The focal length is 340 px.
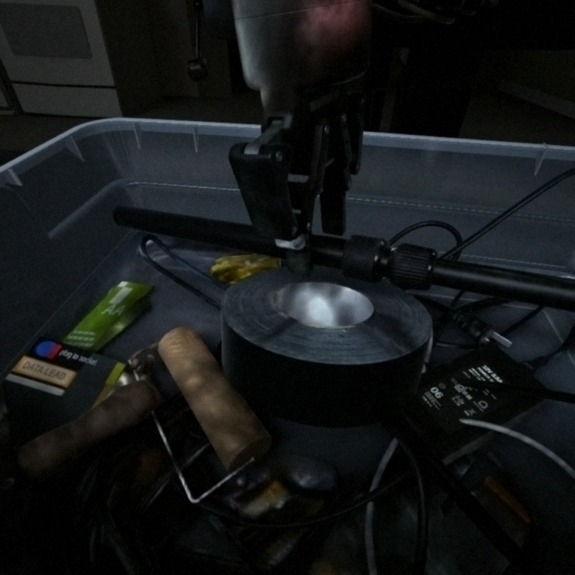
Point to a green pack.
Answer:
(105,317)

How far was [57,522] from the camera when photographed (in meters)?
0.198

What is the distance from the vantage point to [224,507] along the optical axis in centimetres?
21.5

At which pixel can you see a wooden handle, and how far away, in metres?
(236, 444), 0.209 metres

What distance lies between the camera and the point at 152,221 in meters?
0.342

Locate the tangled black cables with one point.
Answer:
(478, 402)

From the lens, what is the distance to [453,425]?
0.724 ft

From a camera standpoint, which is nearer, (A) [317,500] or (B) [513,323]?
(A) [317,500]

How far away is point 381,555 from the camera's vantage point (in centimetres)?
19.0

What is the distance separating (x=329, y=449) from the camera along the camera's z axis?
0.795 ft

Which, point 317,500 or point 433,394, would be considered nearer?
point 317,500

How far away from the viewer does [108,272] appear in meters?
0.365

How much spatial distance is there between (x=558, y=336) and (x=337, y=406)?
0.254m

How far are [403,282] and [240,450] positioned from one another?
15.0 cm

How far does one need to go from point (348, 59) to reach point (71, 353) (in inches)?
11.49

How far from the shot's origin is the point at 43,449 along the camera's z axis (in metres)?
0.189

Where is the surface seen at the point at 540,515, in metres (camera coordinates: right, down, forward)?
(0.158, 0.142, 0.213)

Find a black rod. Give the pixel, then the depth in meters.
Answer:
[430,270], 0.220 meters

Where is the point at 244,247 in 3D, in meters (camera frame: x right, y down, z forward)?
(-0.037, -0.035, 0.294)

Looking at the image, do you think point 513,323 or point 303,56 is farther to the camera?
point 513,323

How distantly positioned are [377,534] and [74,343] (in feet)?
0.914
